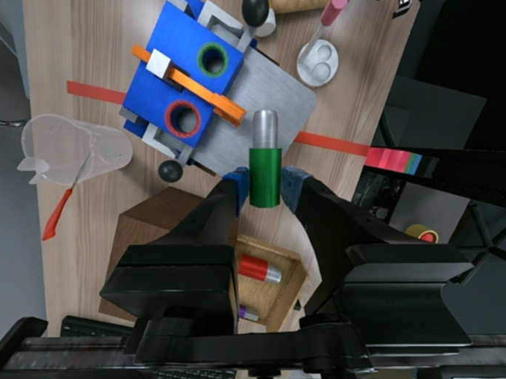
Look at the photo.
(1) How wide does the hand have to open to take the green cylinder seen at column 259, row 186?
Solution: about 2 cm
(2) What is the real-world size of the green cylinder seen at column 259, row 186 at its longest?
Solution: about 6 cm
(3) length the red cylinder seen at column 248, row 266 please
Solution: about 7 cm
